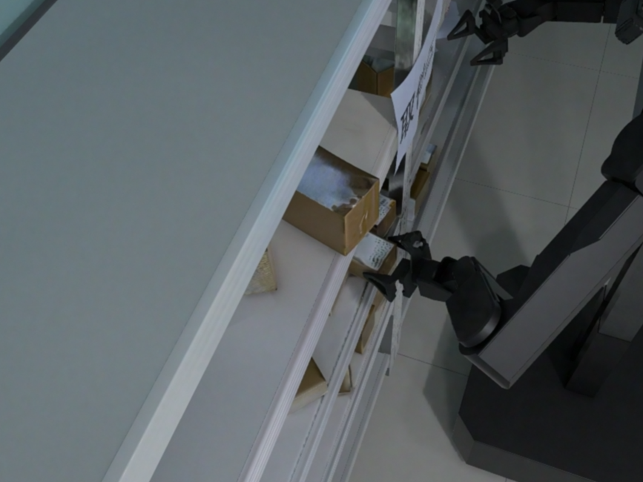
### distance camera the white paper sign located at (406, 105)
About 1.2 metres

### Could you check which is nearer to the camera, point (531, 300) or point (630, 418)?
Point (531, 300)

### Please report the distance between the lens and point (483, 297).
About 1.0 metres

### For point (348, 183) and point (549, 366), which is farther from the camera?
Point (549, 366)

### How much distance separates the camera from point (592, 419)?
About 1.9 metres

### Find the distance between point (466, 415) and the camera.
About 1.9 metres

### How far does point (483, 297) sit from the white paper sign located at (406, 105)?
About 0.4 metres

